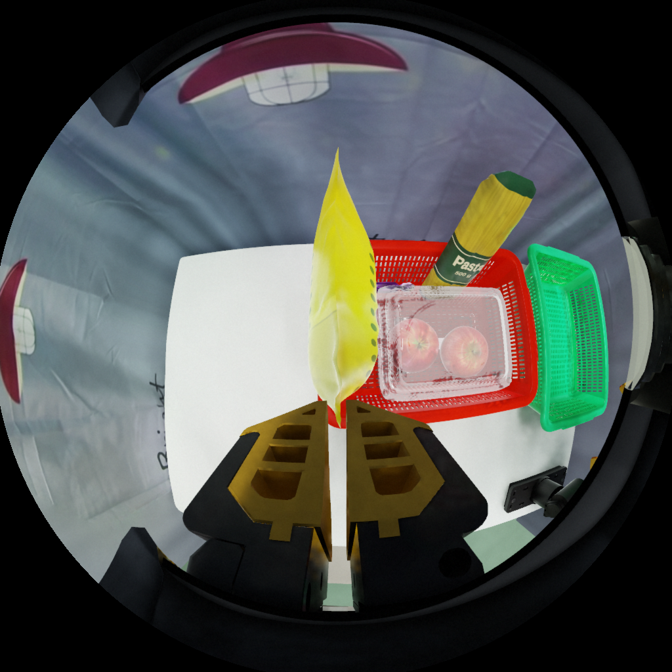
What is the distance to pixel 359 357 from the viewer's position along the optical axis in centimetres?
12.9

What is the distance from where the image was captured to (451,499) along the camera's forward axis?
0.034 m

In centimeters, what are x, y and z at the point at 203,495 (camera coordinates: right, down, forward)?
(-2.7, 3.3, 3.6)

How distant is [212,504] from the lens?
0.034 meters

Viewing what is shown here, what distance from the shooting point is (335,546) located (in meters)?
0.604

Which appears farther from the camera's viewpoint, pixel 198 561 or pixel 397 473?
pixel 397 473

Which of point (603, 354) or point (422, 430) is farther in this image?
point (603, 354)

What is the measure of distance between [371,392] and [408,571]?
1.221ft

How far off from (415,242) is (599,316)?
0.488 metres

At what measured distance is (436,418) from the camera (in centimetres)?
28.3

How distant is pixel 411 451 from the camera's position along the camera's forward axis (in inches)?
2.08

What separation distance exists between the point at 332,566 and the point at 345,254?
102.1 cm

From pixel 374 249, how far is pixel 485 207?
0.545 ft

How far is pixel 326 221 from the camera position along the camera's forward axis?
123 mm

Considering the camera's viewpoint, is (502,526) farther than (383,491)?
Yes

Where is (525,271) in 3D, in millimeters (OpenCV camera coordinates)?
(382, -130, 355)

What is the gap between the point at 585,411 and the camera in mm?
268
